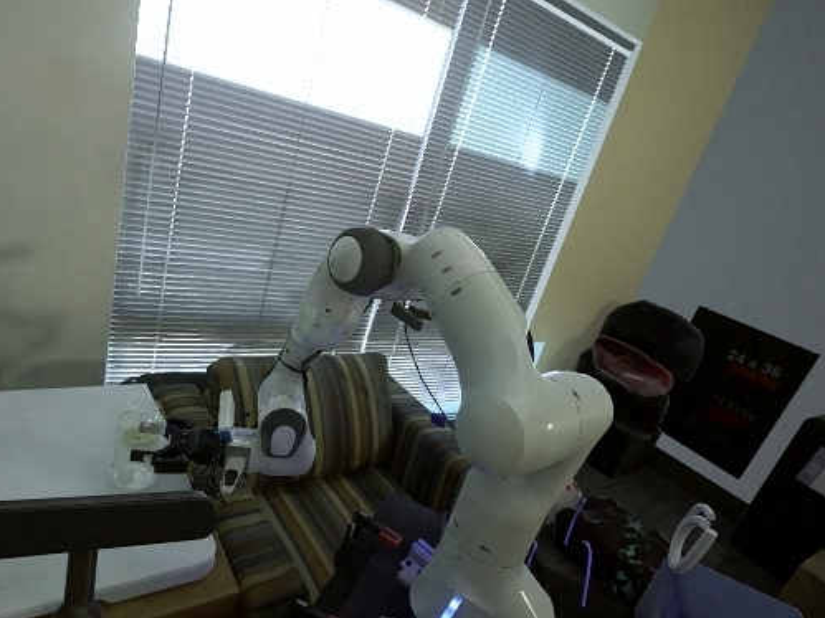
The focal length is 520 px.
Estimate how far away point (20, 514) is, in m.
0.324
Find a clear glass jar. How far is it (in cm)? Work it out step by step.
Location: (146, 418)
Opposite edges: (132, 490), (142, 396)
Apparent span = √((142 - 132)² + (490 - 396)²) = 95 px
Physical span ≈ 17.7 cm
Distance from the camera = focal length · physical span / apparent span = 520 · 17.7 / 95 = 96.9 cm
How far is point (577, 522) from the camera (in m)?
2.103
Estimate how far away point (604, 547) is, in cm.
201.3
